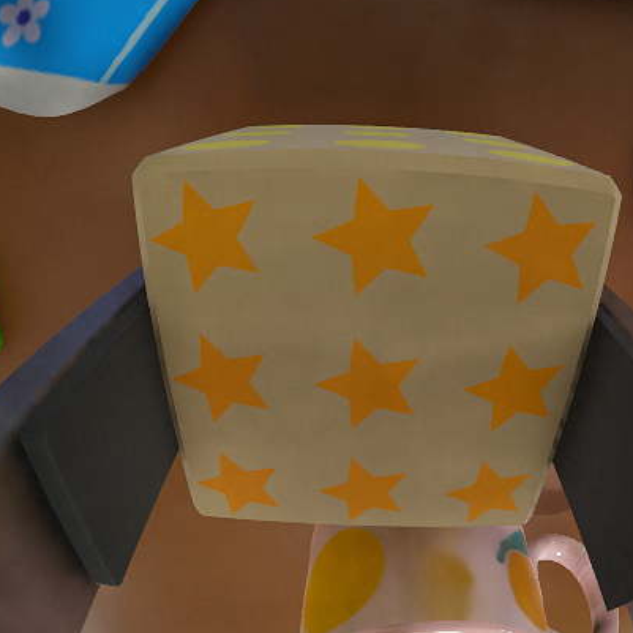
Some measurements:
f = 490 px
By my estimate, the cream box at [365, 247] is 51mm from the camera.
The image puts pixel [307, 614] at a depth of 152mm.
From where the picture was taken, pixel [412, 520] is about 68mm away.
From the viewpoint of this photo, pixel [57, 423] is 38mm away.
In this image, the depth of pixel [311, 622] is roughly 145mm.
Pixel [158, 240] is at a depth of 53mm.
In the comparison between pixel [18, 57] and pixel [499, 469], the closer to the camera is pixel [499, 469].
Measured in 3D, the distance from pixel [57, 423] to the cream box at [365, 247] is 35mm.
